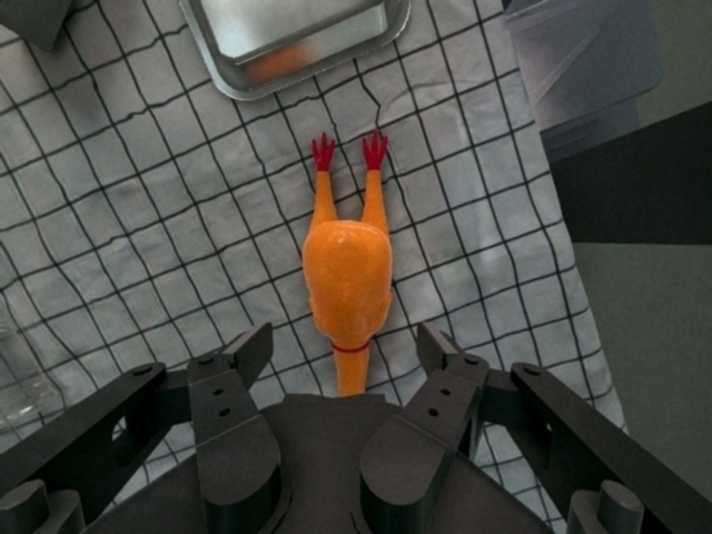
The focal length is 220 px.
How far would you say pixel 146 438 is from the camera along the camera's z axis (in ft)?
0.235

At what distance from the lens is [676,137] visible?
224 mm

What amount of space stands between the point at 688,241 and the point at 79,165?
64.2 centimetres

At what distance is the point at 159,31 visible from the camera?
0.193 m

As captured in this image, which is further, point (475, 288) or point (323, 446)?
point (475, 288)

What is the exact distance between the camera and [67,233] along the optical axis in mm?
216

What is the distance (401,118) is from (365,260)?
14.5cm

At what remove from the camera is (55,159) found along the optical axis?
0.208m

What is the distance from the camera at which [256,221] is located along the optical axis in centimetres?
21.4

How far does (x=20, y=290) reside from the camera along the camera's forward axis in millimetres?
217

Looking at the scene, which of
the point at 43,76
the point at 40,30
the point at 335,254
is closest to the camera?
the point at 335,254

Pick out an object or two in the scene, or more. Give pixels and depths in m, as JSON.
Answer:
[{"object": "rubber chicken", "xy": [347, 256], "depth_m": 0.145}]

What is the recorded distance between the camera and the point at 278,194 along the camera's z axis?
209 mm

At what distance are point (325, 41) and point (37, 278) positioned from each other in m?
0.356

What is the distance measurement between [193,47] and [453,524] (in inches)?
13.02

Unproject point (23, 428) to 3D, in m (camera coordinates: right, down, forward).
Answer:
(-0.371, 0.181, 0.241)

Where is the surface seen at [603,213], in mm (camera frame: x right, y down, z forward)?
(357, -78, 312)
